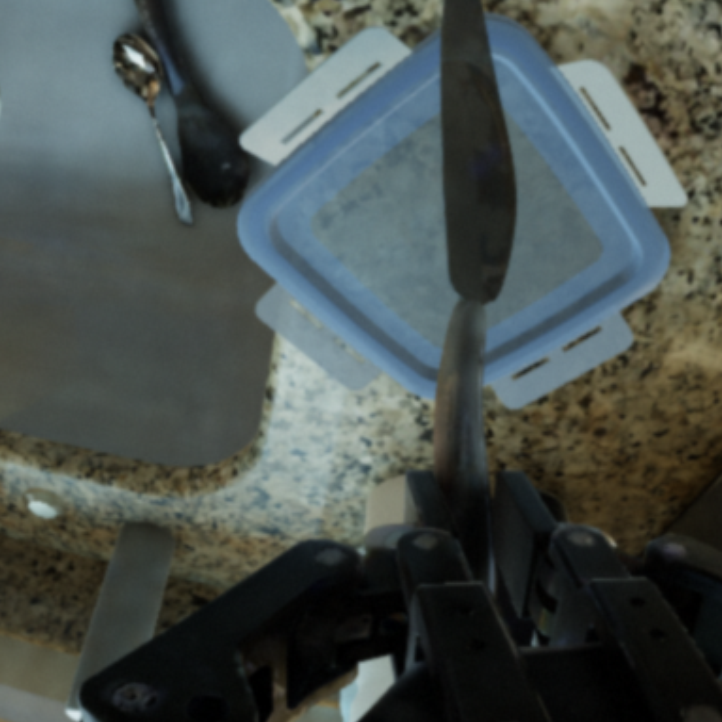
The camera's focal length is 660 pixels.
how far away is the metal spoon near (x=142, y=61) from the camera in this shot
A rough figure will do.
roughly 20 inches

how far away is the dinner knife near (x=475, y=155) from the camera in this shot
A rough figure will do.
roughly 7 inches

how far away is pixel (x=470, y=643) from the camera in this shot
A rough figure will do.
roughly 3 inches

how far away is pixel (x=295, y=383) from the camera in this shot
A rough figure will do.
roughly 16 inches

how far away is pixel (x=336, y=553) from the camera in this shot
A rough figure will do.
roughly 4 inches

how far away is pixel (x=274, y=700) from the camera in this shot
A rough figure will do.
roughly 4 inches

